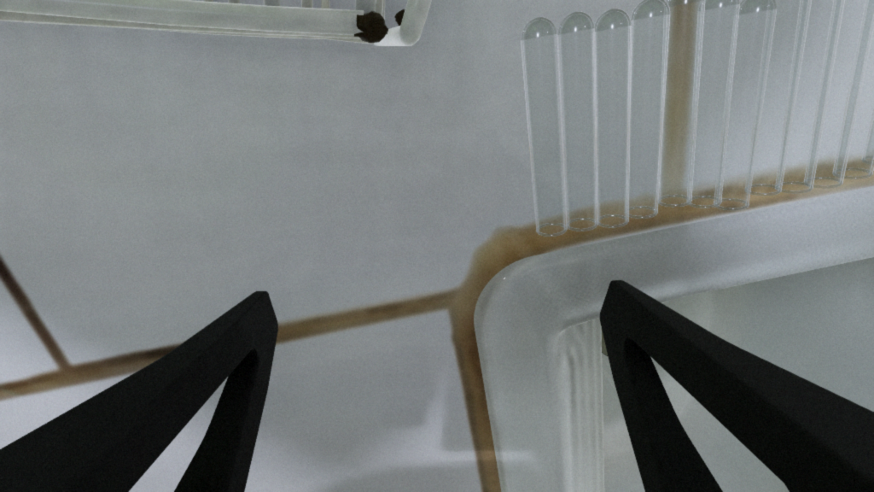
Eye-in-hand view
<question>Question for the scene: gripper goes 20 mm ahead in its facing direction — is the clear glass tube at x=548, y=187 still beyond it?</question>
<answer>Yep.</answer>
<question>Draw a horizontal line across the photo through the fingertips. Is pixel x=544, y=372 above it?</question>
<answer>Nope.</answer>
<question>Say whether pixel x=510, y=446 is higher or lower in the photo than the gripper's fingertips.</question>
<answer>Pixel x=510, y=446 is lower in the photo.</answer>
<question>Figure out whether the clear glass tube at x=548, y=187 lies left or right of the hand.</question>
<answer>Right!</answer>
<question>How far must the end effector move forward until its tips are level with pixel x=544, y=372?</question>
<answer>About 36 mm along the axis.</answer>
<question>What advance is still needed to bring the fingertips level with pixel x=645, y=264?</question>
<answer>51 mm or so.</answer>
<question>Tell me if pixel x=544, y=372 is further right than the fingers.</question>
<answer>Yep.</answer>
